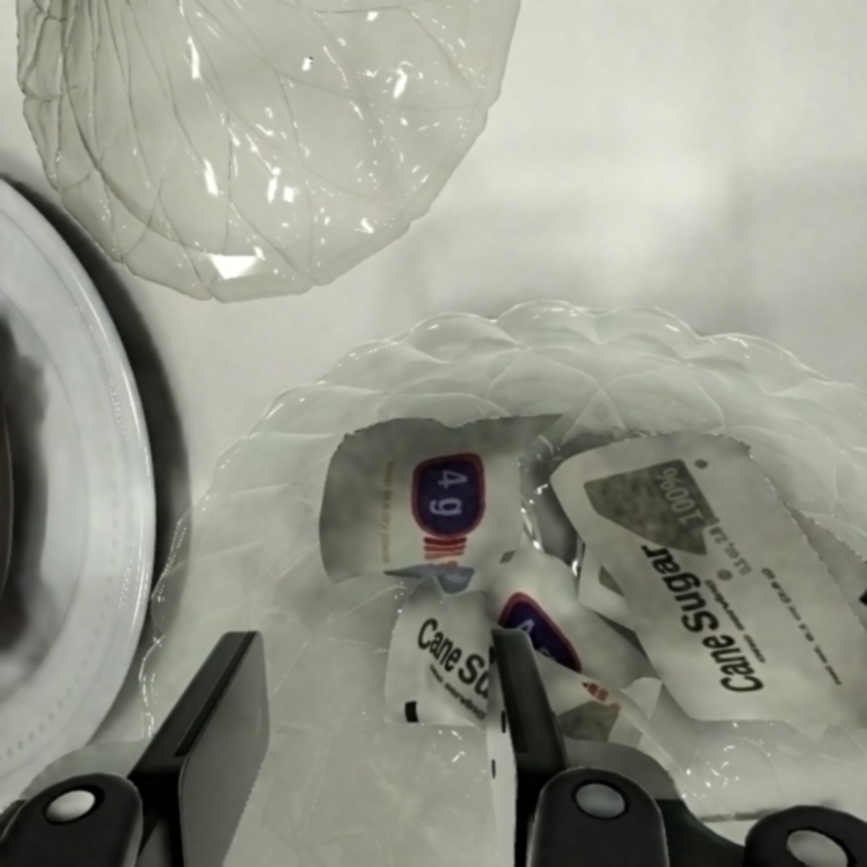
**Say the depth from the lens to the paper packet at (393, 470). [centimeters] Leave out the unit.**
11.2

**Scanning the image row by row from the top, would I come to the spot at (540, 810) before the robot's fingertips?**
no

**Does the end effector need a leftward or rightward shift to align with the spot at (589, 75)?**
right

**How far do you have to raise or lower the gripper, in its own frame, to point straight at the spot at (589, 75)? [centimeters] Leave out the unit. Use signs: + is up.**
+10.8

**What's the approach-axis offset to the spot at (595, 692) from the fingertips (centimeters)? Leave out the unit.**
0.7

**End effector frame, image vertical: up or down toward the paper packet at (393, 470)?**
up

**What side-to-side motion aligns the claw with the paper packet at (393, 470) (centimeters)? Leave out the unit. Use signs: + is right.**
+0.3

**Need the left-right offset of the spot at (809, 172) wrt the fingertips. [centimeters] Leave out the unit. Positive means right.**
+7.8

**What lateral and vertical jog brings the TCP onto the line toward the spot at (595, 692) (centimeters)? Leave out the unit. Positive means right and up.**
+3.9, -0.7

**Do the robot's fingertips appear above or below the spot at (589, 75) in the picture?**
below

